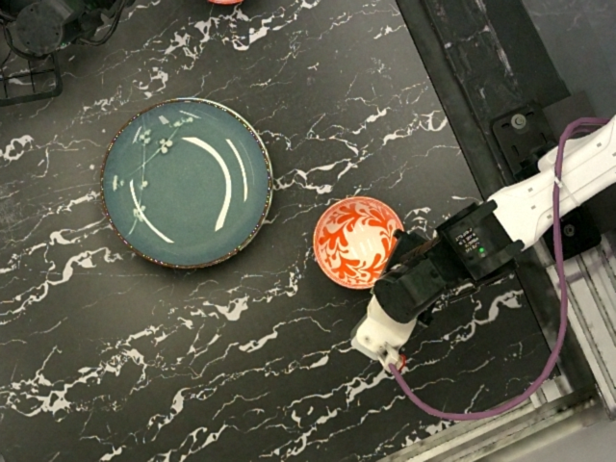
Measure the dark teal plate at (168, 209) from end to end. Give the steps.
Real span: about 21.3 cm
Endpoints: (100, 183), (271, 183)
Apparent span = 271 - 100 = 171 px
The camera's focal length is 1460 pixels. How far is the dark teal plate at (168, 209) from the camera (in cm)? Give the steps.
Depth = focal length * real span / apparent span = 1460 * 21.3 / 171 = 181.9 cm
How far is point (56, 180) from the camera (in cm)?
187.1
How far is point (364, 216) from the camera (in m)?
1.840
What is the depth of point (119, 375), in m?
1.861
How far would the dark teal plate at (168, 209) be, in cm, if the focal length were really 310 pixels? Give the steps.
Depth = focal length * real span / apparent span = 310 * 21.3 / 171 = 38.6 cm
